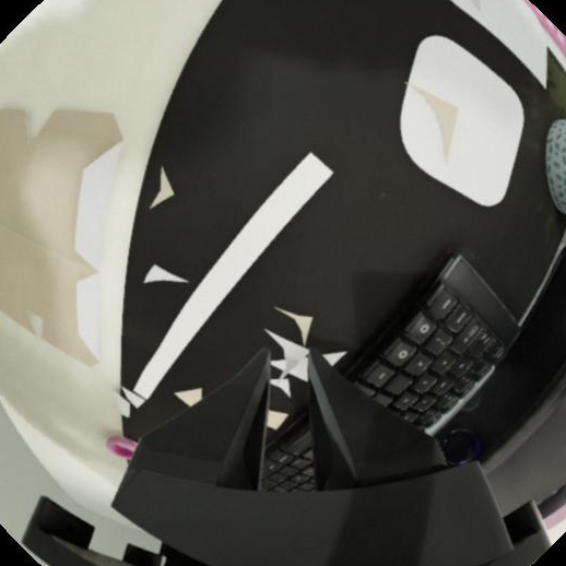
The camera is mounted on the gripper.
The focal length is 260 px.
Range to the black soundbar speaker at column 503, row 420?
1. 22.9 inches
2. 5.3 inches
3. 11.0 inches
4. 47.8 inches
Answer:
2
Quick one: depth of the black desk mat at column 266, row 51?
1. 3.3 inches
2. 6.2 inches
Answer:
1
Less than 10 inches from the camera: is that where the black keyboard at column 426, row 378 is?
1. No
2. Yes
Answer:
2
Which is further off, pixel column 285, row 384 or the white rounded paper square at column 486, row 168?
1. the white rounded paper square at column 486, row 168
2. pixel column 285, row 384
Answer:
2
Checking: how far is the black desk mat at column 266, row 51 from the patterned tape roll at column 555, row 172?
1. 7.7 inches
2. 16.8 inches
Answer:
1
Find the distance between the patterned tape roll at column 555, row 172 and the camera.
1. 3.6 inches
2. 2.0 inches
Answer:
1
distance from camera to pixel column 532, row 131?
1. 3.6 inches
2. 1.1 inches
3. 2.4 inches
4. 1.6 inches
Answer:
1
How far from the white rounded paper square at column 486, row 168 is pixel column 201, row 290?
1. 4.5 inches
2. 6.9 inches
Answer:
2
